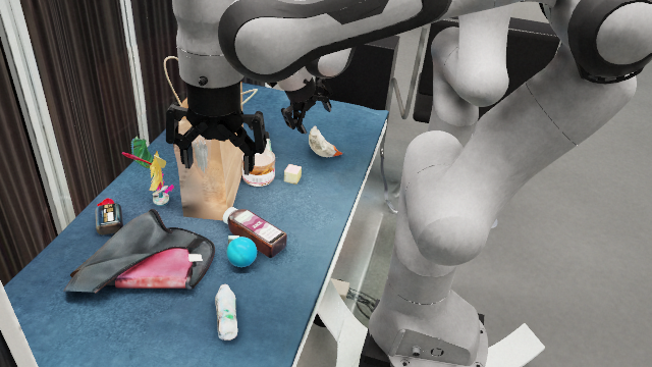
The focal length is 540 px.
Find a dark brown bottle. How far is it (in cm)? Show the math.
Location: (241, 224)
Edge pixels: (230, 214), (283, 249)
Span in the image = sqrt((283 - 230)^2 + (249 - 214)^2) = 64 px
Physical span: about 14.5 cm
Distance = focal length * physical span / span in the image = 540 * 14.5 / 64 = 122.3 cm
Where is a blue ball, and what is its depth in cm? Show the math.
Location: (236, 252)
Edge pixels: (226, 251), (256, 251)
Span in the image = 256 - 226 = 30 px
Physical span: about 6.2 cm
Distance = focal length * physical span / span in the image = 540 * 6.2 / 30 = 111.6 cm
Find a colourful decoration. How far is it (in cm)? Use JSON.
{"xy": [141, 156], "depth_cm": 121.1}
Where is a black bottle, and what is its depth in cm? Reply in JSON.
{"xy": [104, 225], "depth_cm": 116.9}
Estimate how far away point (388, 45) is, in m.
2.920
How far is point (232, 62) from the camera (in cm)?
60.7
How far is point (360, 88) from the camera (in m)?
3.071
